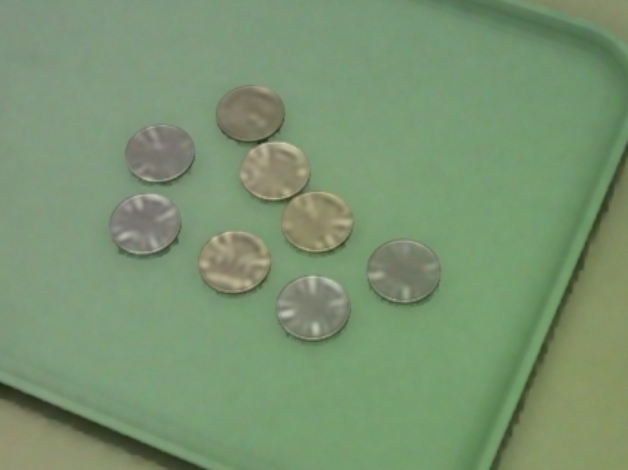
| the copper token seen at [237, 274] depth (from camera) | 0.517 m. |
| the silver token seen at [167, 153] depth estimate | 0.543 m. |
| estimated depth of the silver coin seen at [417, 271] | 0.516 m. |
